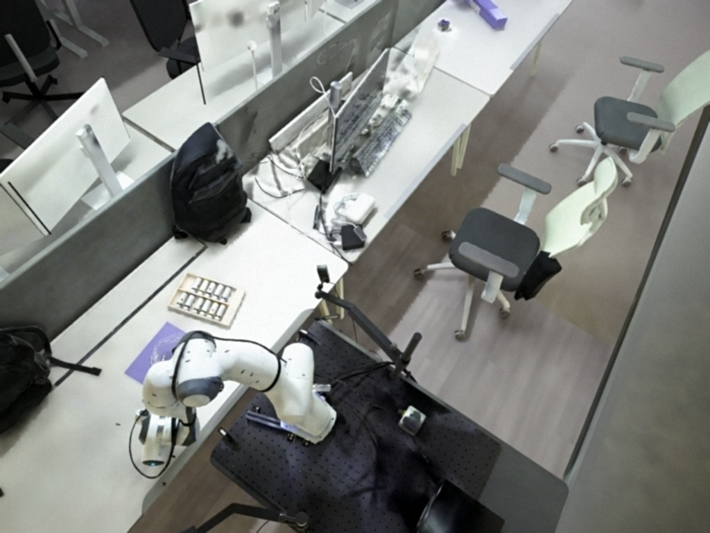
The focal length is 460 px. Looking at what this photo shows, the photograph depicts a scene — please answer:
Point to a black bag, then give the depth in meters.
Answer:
[21,373], 1.584 meters

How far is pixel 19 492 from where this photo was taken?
1.587 metres

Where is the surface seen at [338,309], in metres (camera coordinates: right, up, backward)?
(-0.103, -0.263, -2.767)

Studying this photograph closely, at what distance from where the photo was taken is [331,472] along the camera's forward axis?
1672 millimetres

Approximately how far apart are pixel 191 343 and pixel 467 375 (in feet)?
6.221

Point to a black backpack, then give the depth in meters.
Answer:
[204,155], 1.872 meters

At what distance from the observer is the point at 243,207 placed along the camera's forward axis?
7.213 feet

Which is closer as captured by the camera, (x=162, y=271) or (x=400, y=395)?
(x=400, y=395)

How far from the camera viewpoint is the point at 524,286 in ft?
7.930

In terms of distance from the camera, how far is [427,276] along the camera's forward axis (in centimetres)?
304.9

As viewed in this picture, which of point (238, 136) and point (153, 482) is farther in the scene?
point (238, 136)

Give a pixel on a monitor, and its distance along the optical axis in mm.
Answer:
(354, 110), 2230 mm

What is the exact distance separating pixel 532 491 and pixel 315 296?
1103 millimetres

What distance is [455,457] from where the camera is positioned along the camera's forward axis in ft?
5.698

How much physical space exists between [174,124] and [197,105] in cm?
19.4

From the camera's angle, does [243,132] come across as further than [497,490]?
Yes

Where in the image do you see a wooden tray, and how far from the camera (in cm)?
[234, 296], 201.7 cm

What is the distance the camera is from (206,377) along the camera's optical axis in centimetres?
121.0

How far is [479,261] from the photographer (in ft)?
7.569

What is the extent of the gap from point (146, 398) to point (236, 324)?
72.2 centimetres

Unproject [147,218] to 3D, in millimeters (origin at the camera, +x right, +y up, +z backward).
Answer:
(-901, 206, -1974)

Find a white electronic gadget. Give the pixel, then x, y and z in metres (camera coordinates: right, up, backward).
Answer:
(363, 206), at (0.043, 0.301, -2.283)
